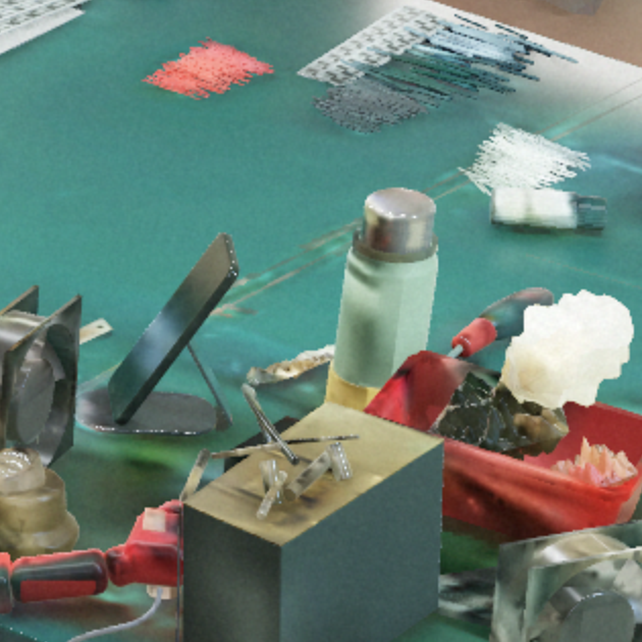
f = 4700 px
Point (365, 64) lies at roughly 417cm from the camera.
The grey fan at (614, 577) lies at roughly 304cm from the camera.
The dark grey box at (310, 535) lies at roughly 309cm from the camera.
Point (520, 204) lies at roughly 388cm from the camera.
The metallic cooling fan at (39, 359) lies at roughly 338cm from the camera.
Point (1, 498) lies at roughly 329cm from the camera.
